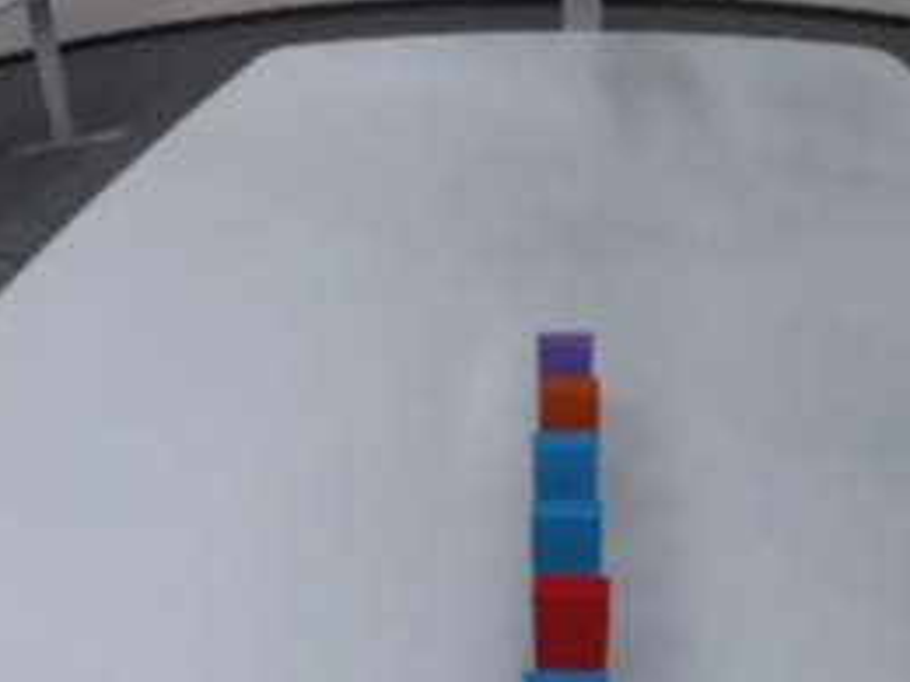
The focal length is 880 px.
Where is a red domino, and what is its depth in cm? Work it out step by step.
Position in the image: (554, 603)
Edges: (532, 622), (609, 622)
Size in the image = 609 - 532 = 77 px
Actual size ≈ 2.0 cm
Depth = focal length · actual size / size in the image = 880 · 2.0 / 77 = 22.9 cm
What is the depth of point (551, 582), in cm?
22.9
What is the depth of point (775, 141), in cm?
62.1
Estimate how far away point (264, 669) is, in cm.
25.9
